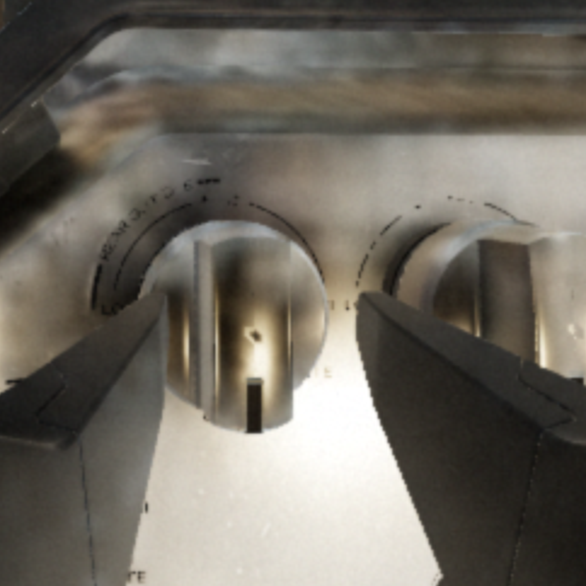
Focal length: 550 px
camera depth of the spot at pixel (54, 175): 5 inches
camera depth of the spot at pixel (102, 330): 3 inches
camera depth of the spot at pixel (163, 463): 6 inches
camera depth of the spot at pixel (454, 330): 4 inches
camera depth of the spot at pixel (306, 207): 6 inches
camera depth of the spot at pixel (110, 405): 3 inches
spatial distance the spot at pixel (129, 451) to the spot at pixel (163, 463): 3 inches
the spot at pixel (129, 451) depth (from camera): 3 inches
